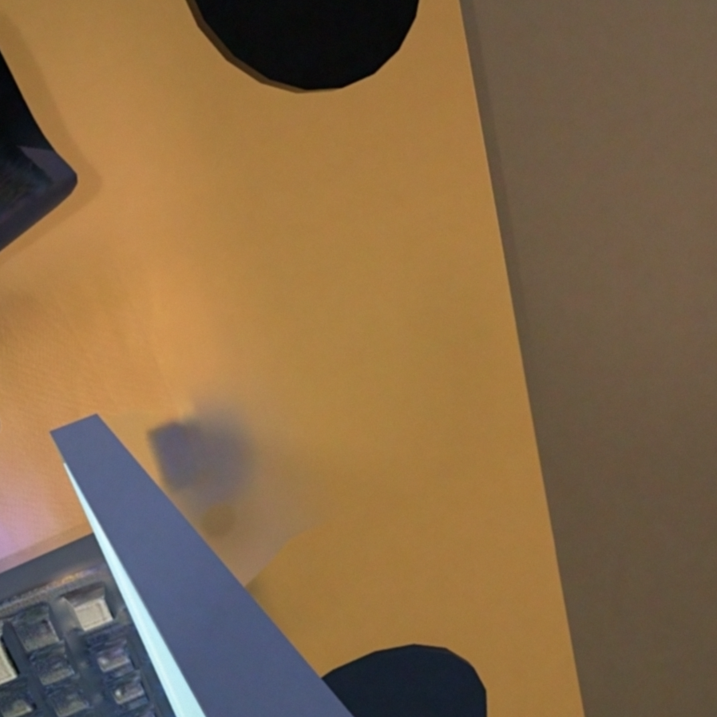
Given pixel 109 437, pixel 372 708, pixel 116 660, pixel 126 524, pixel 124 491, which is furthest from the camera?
pixel 372 708

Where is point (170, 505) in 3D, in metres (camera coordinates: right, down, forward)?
(-0.054, 0.043, 0.218)

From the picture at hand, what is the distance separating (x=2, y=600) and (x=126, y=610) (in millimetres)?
52

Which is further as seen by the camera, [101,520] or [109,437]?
[109,437]

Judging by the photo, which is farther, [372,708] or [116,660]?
[372,708]

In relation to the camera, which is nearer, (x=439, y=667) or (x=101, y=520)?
(x=101, y=520)

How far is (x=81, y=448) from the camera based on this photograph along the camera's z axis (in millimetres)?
282

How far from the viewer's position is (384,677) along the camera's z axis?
452 millimetres

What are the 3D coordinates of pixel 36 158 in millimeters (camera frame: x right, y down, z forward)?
(-127, -80, 295)

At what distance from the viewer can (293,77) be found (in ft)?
1.134

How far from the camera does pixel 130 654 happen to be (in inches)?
13.60

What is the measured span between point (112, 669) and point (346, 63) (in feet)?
0.999

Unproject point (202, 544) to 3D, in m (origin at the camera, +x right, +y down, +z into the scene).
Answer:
(-0.040, 0.048, 0.192)

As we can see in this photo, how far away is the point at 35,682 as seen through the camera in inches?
13.59

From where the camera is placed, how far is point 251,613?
0.160m

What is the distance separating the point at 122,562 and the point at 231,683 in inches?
2.57

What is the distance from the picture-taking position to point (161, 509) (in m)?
0.217

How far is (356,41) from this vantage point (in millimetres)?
354

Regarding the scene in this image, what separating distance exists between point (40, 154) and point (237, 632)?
22.2cm

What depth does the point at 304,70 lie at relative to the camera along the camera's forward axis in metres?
0.347

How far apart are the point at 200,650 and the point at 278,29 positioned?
0.925 feet

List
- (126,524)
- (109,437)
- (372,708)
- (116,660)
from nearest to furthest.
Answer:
(126,524) < (109,437) < (116,660) < (372,708)
